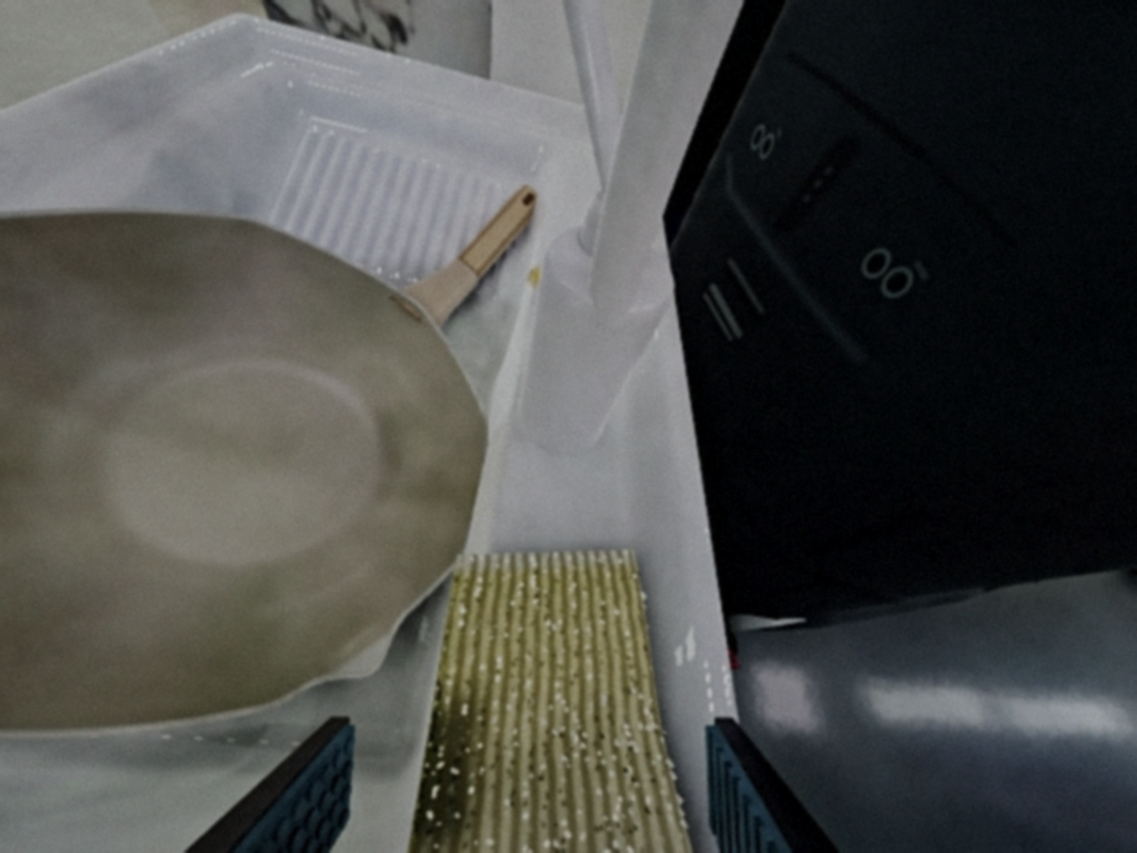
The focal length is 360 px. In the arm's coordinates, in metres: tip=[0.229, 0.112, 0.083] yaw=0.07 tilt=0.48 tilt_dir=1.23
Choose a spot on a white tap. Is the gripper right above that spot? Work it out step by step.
White tap: pixel (588, 347)
Spot straight below the gripper: (523, 715)
Gap right in the image ≈ 0.010 m
Gap up in the image ≈ 0.117 m
Image right, in the arm's axes = (cos(yaw), sin(yaw)) = (cos(0.07), sin(0.07)) = (0.998, 0.070)
Image up, in the arm's axes = (-sin(yaw), cos(yaw)) = (-0.070, 0.998)
Move = gap right * image right + gap up * image up = 0.010 * (0.998, 0.070) + 0.117 * (-0.070, 0.998) = (0.002, 0.117) m
Goal = tip + move = (0.229, 0.112) + (0.002, 0.117) = (0.231, 0.229) m
Distance to move = sqrt(0.002^2 + 0.117^2) = 0.117 m
Lined up (within 0.02 m)? 0.117 >= 0.02, so no
